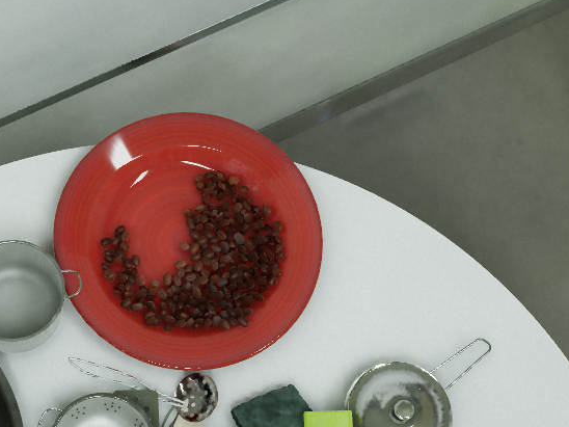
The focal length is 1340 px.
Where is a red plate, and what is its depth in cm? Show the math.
Location: (123, 183)
Opposite edges: (144, 118), (234, 364)
Span in pixels = √((234 - 144)² + (364 - 118)²) = 262 px
True span ≈ 25.8 cm
Distance from the camera = focal length · true span / span in pixels = 1340 · 25.8 / 262 = 132.0 cm
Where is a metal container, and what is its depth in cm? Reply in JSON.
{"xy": [10, 303], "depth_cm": 127.7}
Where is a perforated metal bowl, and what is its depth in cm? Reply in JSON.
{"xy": [100, 425], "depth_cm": 123.4}
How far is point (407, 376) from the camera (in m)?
1.235
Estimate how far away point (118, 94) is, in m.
1.635
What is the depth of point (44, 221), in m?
1.306
